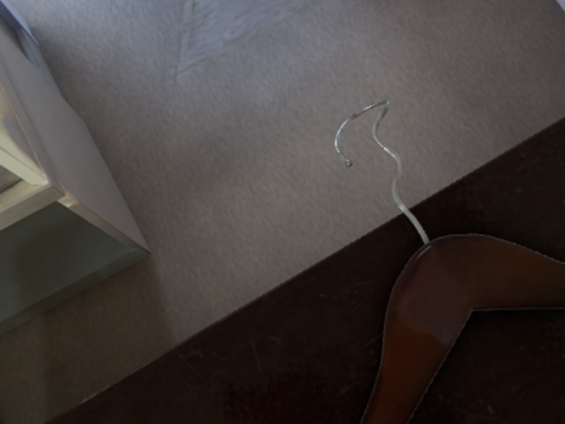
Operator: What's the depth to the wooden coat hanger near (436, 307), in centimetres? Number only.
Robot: 28.2
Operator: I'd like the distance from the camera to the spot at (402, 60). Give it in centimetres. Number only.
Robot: 121.0
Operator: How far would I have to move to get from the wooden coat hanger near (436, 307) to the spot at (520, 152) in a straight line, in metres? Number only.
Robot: 0.107
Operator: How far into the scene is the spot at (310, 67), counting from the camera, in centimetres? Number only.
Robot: 121.2
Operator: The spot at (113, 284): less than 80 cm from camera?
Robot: nope
